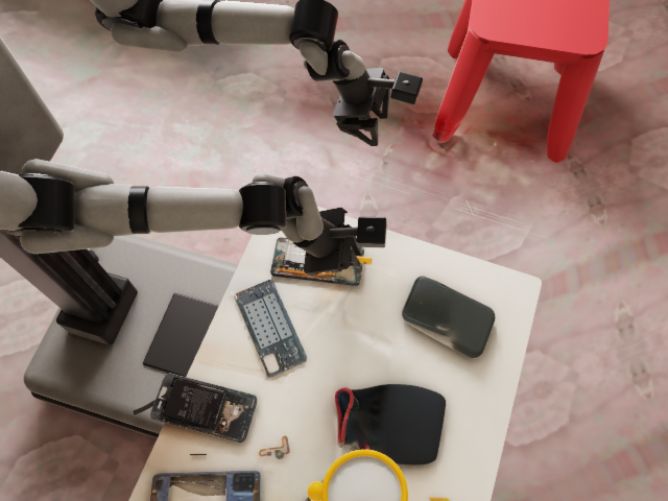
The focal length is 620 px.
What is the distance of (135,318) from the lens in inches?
62.38

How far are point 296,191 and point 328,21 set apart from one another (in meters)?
0.245

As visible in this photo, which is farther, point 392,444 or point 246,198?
point 392,444

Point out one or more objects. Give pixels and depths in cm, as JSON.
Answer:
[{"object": "dark grey phone back cover", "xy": [276, 340], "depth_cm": 101.6}, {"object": "black open phone", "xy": [235, 421], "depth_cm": 95.5}, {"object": "black case", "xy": [430, 303], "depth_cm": 102.1}]

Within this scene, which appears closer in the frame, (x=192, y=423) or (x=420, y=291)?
(x=192, y=423)

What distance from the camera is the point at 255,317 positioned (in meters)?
1.034

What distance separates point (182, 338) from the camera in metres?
1.553

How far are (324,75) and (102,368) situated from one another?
3.251 feet

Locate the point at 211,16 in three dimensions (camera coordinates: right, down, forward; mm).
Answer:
(-180, -343, 904)

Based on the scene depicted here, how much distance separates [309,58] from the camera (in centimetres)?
88.9

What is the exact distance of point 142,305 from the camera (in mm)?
1600

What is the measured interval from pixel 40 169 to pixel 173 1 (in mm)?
336

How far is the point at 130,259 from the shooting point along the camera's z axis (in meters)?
1.657

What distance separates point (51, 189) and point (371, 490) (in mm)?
525

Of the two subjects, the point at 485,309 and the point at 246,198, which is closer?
the point at 246,198

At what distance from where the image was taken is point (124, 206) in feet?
2.592

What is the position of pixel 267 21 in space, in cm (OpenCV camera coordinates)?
(-9.5, -32.8, 88.5)

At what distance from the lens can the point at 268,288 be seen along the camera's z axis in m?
1.056
